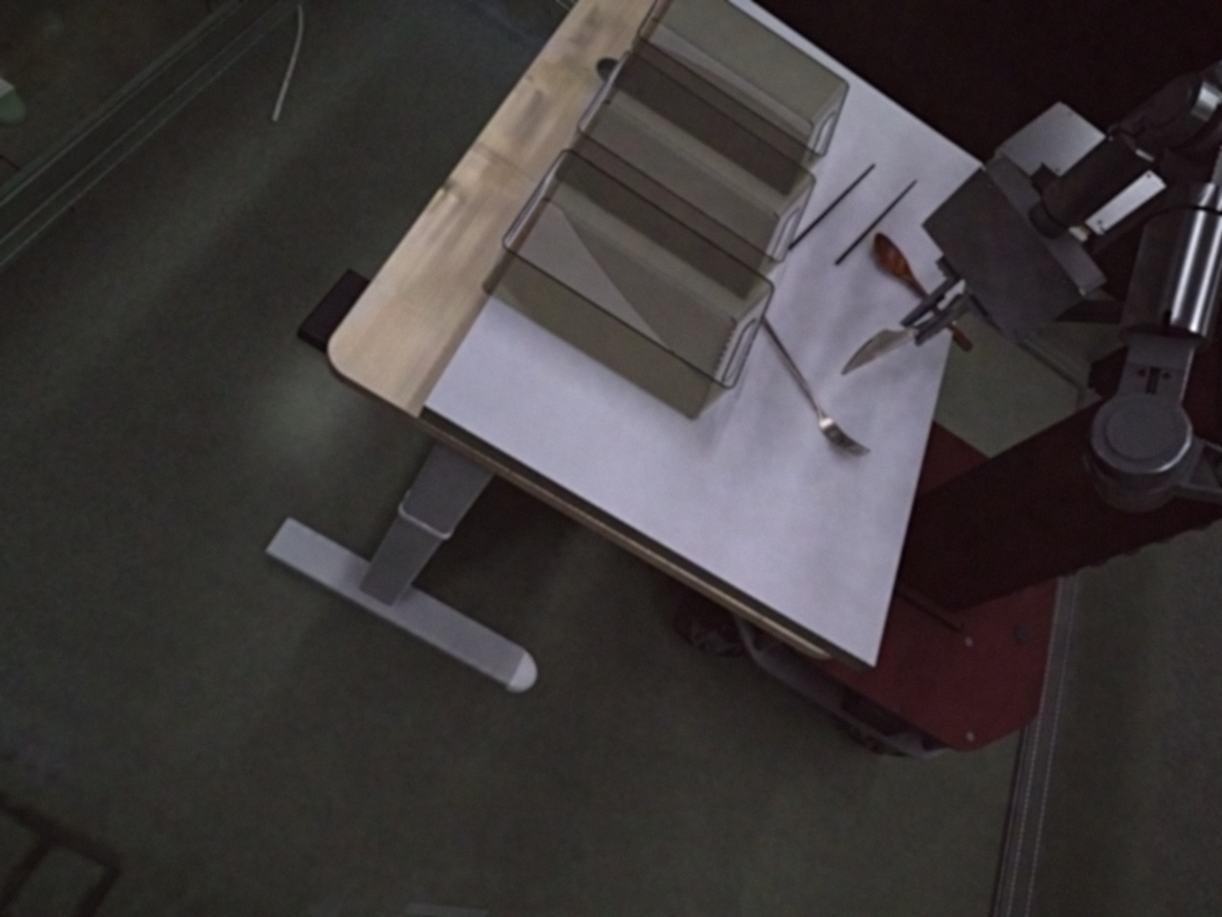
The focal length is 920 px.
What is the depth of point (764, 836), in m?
1.494
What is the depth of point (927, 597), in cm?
138.0
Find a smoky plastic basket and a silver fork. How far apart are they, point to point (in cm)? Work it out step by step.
Smoky plastic basket: pixel (641, 323), depth ≈ 96.4 cm
Silver fork: pixel (831, 426), depth ≈ 101.4 cm
Offset in the image plane ≈ 23.5 cm
Depth offset = 101.4 − 96.4 = 5.0 cm
Straight-line distance = √(offset in the image plane² + depth offset²) = √(23.5² + 5.0²) = 24.0 cm
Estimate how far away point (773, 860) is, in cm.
148.6
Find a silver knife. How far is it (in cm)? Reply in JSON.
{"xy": [874, 351], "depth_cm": 90.8}
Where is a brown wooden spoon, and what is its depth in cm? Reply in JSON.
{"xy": [899, 268], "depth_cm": 116.3}
